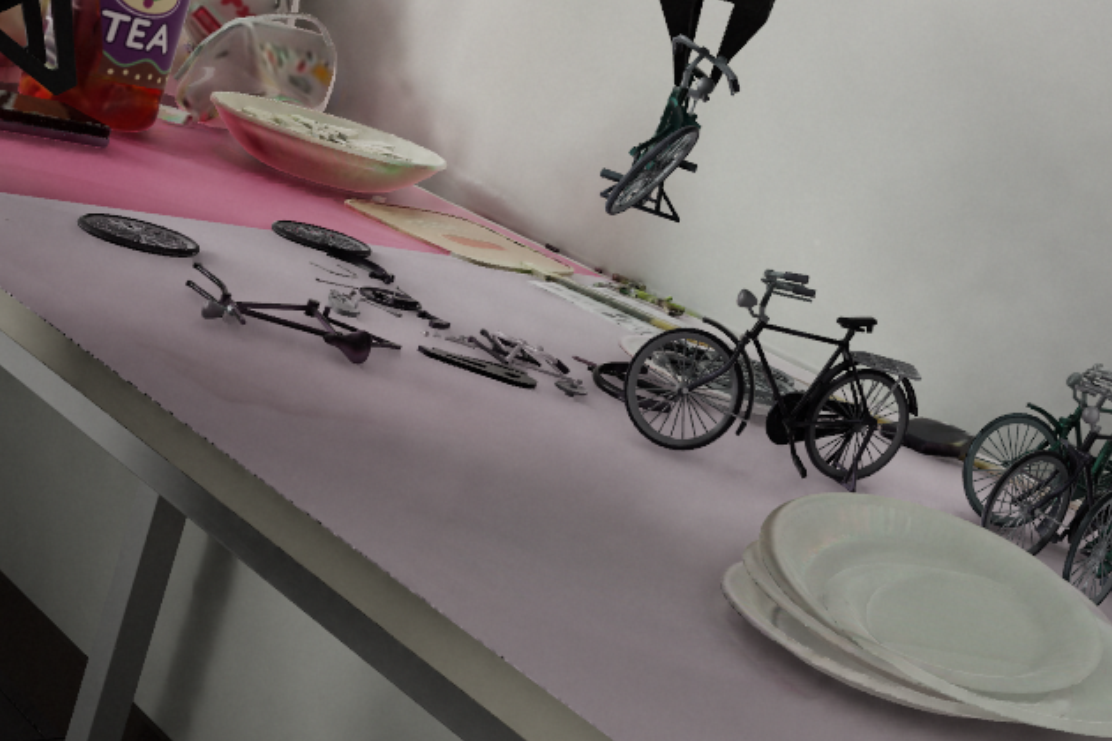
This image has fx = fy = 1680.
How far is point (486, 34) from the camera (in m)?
1.57
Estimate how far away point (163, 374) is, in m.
0.74
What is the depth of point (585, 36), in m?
1.49
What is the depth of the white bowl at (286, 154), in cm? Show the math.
Physical span ≈ 17.3 cm
Opposite edges: (222, 119), (426, 178)
Span in pixels = √((426 − 222)² + (178 − 119)²) = 212 px
Distance from the camera = focal length × physical span ÷ span in pixels = 1680 × 17.3 ÷ 212 = 137.1 cm
